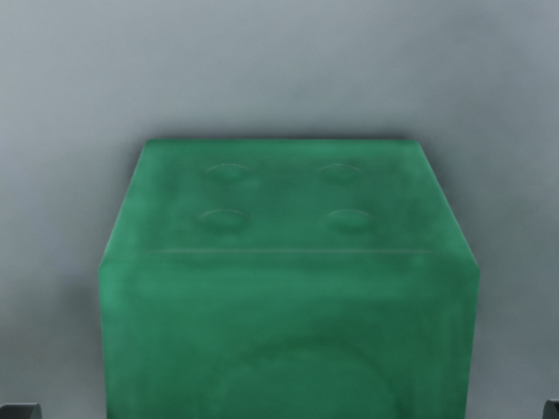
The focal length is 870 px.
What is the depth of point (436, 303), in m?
0.12
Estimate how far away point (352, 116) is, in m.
0.17
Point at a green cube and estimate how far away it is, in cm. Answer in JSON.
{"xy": [317, 264], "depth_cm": 12.2}
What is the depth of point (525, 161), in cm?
17.4
